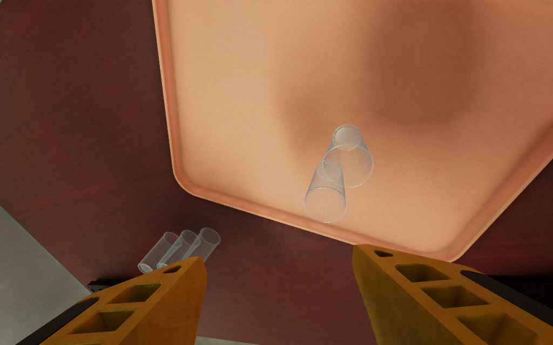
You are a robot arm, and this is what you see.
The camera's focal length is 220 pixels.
The additional distance from the camera to the clear cup seen at (340, 162), beyond point (376, 259), is 0.10 metres.
The distance from the camera to point (104, 234) comes out to 0.38 metres.
Point (482, 270) is at a depth of 0.21 metres.
The distance between the lens and point (307, 330) is 0.35 metres.
Comparing how far point (39, 179) and point (514, 26) are from the camera, the farther is point (39, 179).
